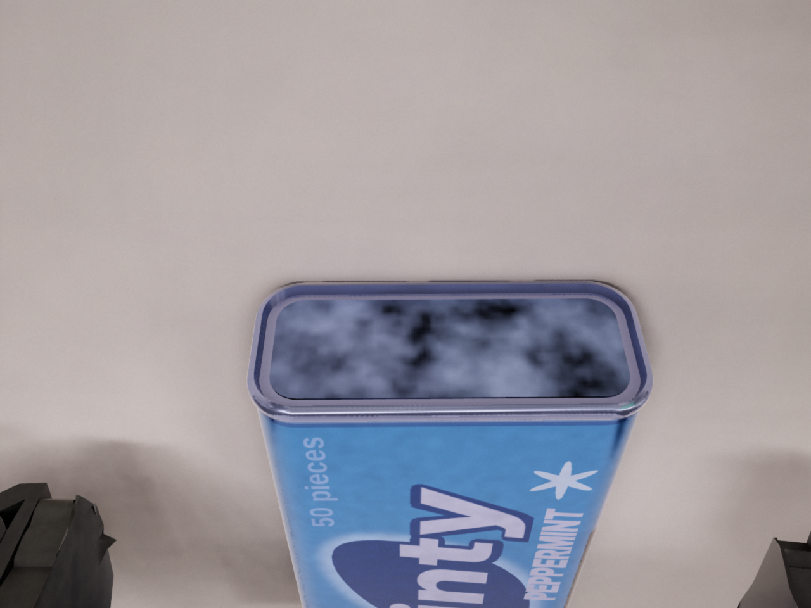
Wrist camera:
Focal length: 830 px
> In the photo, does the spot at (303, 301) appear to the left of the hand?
Yes
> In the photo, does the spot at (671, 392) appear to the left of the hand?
No
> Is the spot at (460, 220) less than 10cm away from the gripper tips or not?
Yes
